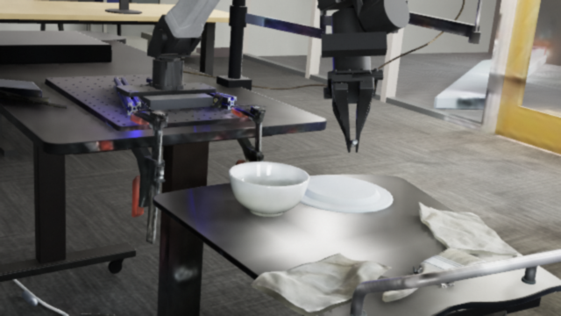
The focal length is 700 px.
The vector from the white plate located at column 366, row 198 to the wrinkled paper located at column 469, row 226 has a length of 0.18 metres.
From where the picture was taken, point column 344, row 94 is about 1.01 metres away.
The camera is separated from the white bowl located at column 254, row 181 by 1.19 metres.
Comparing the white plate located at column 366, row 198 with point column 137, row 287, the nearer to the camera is the white plate located at column 366, row 198.
